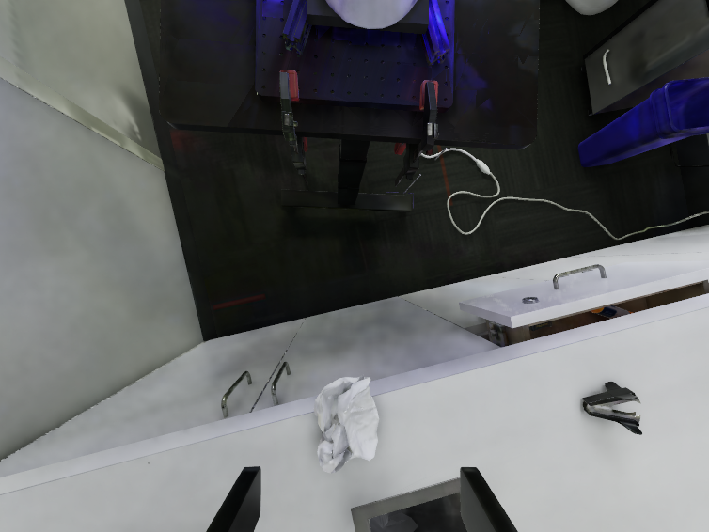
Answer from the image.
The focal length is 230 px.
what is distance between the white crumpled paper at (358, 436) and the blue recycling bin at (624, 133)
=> 1.601 metres.
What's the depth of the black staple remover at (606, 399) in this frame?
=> 0.302 metres.
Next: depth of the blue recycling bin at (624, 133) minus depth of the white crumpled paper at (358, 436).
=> 0.769 metres.
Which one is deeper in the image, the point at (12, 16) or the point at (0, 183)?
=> The point at (12, 16).
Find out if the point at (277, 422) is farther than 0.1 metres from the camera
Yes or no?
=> Yes.
